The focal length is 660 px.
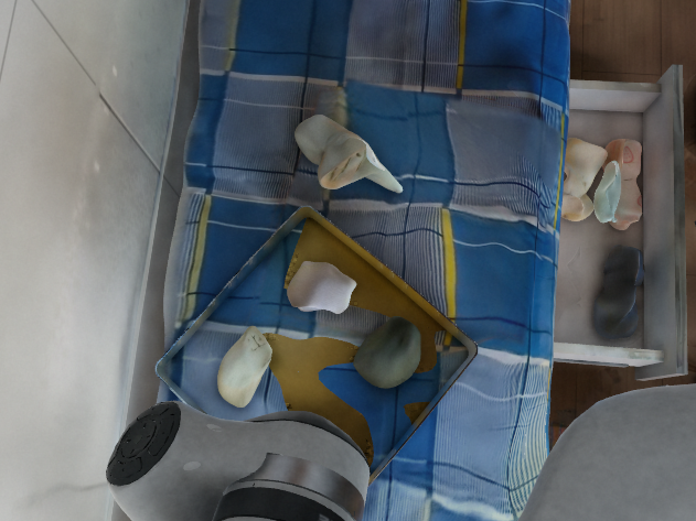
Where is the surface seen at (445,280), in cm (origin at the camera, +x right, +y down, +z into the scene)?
(12.3, 2.6, 85.8)

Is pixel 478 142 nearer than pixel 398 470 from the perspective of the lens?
No

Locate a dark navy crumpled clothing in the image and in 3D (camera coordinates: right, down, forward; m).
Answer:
(618, 292), at (0.423, 0.052, 1.074)

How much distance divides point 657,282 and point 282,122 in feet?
2.076

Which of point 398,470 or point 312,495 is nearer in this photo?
point 312,495

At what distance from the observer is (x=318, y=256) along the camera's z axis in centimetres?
86.5

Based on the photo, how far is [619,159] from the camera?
1.130 metres

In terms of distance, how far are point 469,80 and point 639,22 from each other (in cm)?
67.7

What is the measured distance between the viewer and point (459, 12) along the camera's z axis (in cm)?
94.7

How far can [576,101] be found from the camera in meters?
1.171

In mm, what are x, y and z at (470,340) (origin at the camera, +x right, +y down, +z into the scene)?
(143, 96, 790)

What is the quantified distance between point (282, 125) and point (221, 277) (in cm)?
22.6

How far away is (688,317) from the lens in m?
1.257

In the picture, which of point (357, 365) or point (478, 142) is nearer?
point (357, 365)

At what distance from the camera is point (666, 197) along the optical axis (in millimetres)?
1067

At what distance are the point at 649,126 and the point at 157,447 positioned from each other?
1.027 metres

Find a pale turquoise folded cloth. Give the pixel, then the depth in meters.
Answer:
(605, 204), 1.104 meters

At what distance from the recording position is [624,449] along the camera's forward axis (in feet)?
1.090

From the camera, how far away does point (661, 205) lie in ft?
3.556
